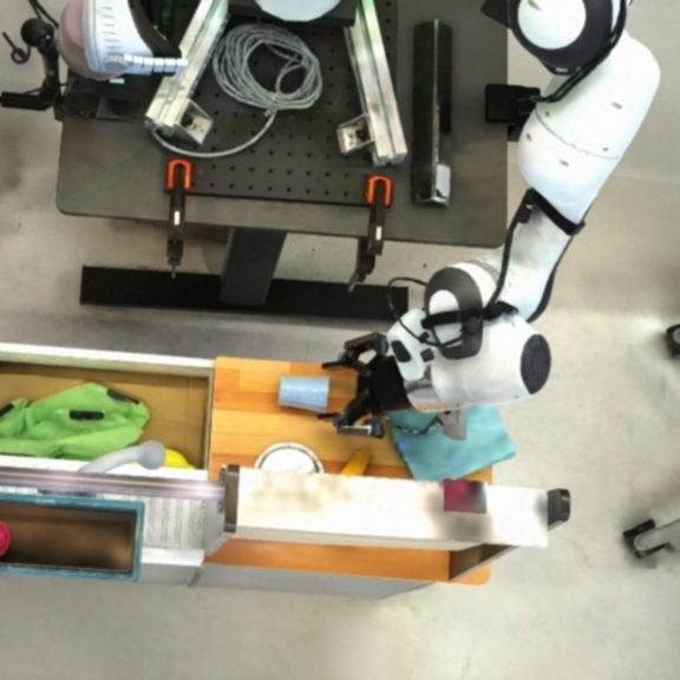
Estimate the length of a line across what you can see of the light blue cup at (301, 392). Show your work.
Physical size ≈ 6.6 cm
Edge pixels: (279, 391), (328, 395)
Size in pixels = √((328 - 279)² + (395 - 391)²) = 49 px
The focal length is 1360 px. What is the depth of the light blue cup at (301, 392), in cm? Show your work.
Depth = focal length · physical size / size in pixels = 1360 · 6.6 / 49 = 183.2 cm
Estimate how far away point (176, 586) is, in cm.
238.7
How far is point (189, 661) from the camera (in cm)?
235.9
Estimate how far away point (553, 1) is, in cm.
135.1
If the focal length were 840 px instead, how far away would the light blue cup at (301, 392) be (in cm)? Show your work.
Depth = focal length · physical size / size in pixels = 840 · 6.6 / 49 = 113.1 cm
